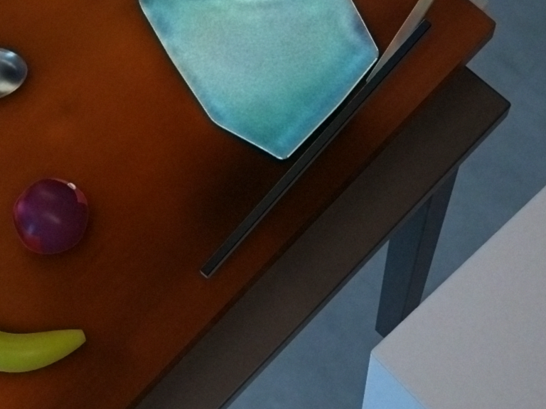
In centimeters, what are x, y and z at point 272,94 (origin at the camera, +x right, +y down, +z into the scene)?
(0.0, -6.6, 80.6)

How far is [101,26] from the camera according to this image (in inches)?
32.56

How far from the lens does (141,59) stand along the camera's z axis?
2.688 feet

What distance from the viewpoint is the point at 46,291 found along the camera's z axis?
0.78m

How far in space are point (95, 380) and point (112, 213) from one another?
101 mm

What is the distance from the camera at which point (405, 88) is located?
807 millimetres

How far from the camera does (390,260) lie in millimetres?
1161

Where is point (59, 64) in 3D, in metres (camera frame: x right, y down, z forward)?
(-0.132, -0.086, 0.821)

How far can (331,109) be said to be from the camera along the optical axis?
0.80 metres

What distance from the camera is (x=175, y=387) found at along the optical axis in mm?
777

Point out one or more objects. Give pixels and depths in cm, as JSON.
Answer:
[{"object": "flat turquoise polygon", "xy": [296, 52], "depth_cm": 81.4}, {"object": "purple-red rounded toy", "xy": [55, 222], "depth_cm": 75.4}]

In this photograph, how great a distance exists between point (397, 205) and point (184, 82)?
5.90 inches

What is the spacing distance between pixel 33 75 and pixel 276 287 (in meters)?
0.20

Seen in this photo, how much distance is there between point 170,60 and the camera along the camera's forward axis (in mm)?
818

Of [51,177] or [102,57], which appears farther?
[102,57]

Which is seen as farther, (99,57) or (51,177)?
(99,57)

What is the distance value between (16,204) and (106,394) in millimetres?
121
